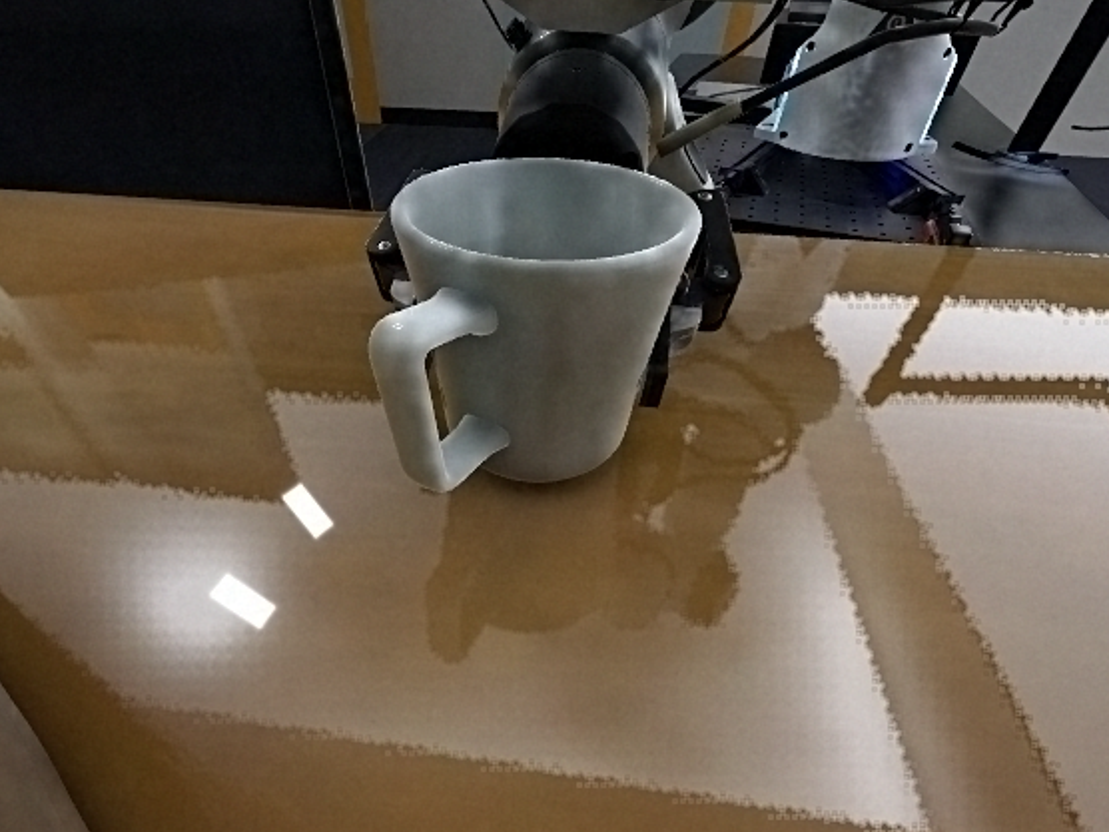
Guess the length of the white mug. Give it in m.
About 0.12 metres.
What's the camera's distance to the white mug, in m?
Looks like 0.14 metres.
